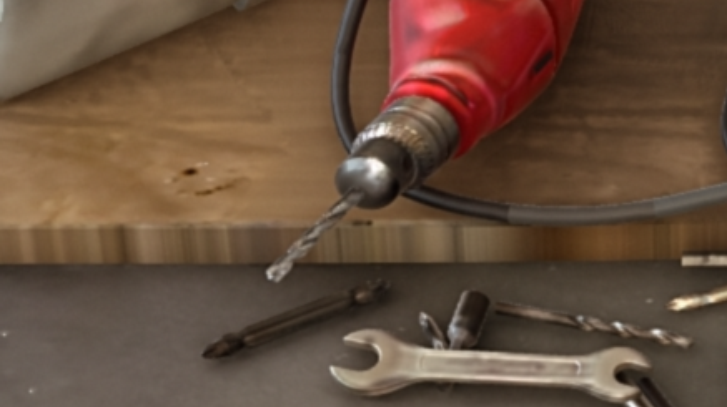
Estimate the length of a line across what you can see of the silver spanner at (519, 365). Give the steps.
Actual span ≈ 11.7 cm
Edges: (377, 362), (653, 369)
Span in pixels = √((653 − 377)² + (369 − 362)²) = 276 px
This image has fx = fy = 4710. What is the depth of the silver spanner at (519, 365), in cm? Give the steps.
Depth = focal length × actual span / span in pixels = 4710 × 11.7 / 276 = 199.7 cm
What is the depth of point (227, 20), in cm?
212.6
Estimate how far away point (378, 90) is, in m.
2.09
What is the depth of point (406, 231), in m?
2.04
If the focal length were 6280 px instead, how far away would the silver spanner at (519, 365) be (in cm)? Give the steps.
Depth = focal length × actual span / span in pixels = 6280 × 11.7 / 276 = 266.2 cm
